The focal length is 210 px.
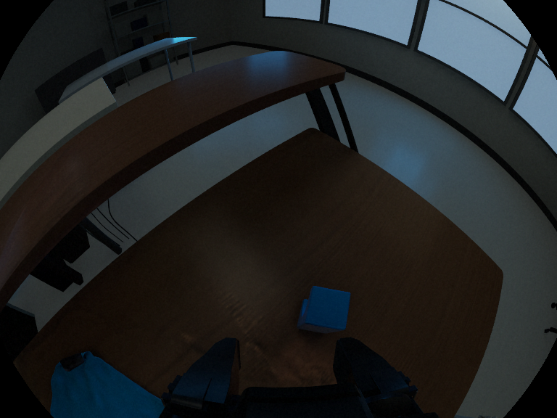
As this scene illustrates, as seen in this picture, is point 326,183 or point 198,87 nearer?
point 198,87

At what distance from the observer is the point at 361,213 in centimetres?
26.2

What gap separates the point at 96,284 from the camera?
0.617 feet

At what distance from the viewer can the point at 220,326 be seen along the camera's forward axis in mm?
180

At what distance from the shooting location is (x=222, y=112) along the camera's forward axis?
0.158m

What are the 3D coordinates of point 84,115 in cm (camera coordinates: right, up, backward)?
(-71.7, 34.7, -49.0)

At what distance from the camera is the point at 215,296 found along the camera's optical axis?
19.8 centimetres

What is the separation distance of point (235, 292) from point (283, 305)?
0.051 m

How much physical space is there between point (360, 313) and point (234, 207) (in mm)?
193

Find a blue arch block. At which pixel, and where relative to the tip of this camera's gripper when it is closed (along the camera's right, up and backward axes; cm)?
(316, 310), offset (2.2, 0.6, -4.2)

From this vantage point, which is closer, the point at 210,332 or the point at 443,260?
the point at 210,332

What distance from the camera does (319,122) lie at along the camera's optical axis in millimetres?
357

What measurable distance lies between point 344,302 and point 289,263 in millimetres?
91

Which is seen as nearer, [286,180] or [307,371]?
[307,371]

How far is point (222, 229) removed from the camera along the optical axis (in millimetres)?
244

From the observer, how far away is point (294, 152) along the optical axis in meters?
0.327

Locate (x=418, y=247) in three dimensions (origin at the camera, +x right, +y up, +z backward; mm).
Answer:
(184, -50, -233)

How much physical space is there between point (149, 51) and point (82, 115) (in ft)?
3.527
